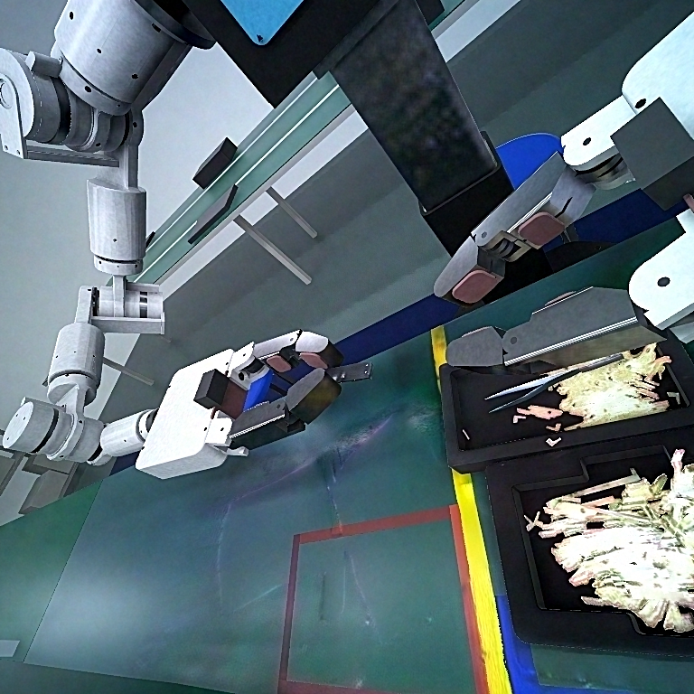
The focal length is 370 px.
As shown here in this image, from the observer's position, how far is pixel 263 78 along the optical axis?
1.531 feet

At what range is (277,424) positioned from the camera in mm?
387

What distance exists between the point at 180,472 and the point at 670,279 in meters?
0.49

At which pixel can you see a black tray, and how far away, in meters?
[531,593], 0.278 meters

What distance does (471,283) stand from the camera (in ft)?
0.97

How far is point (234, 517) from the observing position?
585 millimetres

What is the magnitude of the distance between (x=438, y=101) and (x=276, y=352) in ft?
1.32

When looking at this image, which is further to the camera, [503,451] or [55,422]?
[55,422]

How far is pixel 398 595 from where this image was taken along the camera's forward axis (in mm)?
364

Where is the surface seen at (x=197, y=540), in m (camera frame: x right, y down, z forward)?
(-0.250, 0.325, 0.615)

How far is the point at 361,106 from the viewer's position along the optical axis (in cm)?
50.6

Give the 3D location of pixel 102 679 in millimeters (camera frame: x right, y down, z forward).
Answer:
(-397, 541, 597)

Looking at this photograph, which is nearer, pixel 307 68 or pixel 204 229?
pixel 307 68

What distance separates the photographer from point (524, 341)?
0.23 metres

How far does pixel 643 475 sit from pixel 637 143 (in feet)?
0.80

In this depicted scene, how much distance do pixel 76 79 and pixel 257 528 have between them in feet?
2.20

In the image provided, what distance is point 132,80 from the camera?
0.51 meters

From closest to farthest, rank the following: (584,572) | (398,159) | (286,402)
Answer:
1. (584,572)
2. (286,402)
3. (398,159)
